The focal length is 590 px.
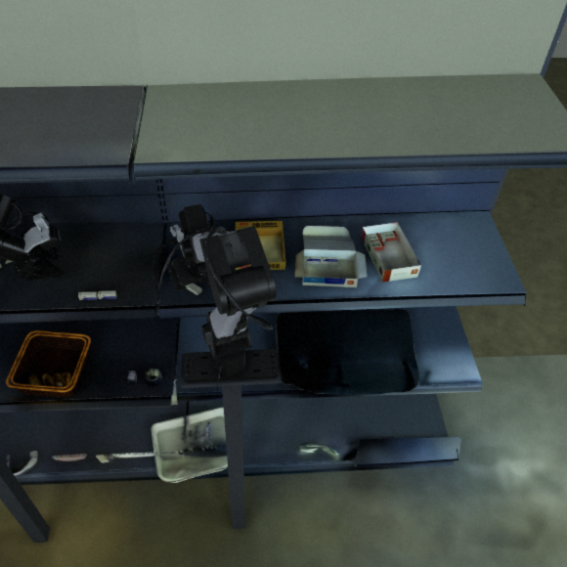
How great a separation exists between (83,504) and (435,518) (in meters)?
1.152

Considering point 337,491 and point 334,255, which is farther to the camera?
point 337,491

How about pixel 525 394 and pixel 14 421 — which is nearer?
pixel 14 421

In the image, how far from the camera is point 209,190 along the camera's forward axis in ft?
5.014

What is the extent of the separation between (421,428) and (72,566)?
120.7 cm

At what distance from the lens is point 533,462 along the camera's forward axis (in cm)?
210.1

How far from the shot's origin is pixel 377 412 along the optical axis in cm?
210.6

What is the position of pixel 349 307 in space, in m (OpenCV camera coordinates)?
(0.159, 0.058, 1.433)

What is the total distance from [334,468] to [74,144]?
1.345m

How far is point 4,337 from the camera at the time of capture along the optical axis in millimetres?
1793

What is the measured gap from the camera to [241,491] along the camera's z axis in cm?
169.0

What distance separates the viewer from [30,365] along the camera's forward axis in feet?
5.654

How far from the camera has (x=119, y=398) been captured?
1.671 meters

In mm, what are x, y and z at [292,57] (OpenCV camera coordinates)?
(20, -491, 1282)

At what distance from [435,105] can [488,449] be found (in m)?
1.364

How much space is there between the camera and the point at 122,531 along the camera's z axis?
6.201 feet

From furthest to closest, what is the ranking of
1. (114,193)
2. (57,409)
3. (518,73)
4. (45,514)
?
1. (45,514)
2. (57,409)
3. (114,193)
4. (518,73)
